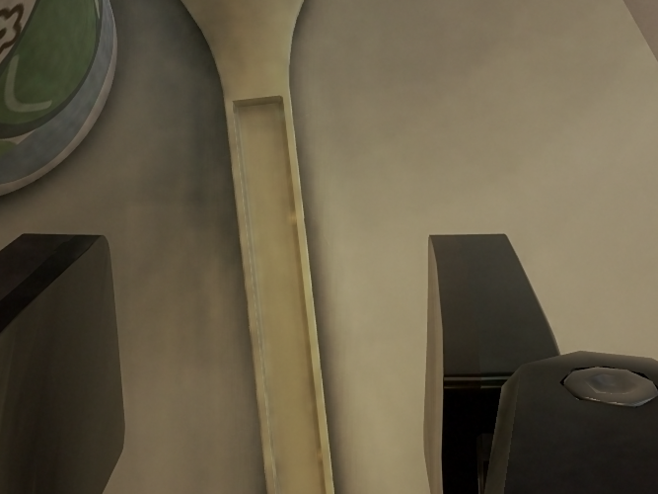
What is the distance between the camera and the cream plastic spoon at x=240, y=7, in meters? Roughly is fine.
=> It's 0.20 m away.
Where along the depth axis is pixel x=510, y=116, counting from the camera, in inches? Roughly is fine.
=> It's roughly 8 in from the lens.
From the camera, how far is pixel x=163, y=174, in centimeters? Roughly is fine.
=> Roughly 20 cm from the viewpoint.
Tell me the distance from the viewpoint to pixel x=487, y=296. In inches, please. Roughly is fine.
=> It's 3 in away.
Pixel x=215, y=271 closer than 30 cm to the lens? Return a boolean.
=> True
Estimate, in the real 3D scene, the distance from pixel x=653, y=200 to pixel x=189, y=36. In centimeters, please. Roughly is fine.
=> Best guess: 9 cm.
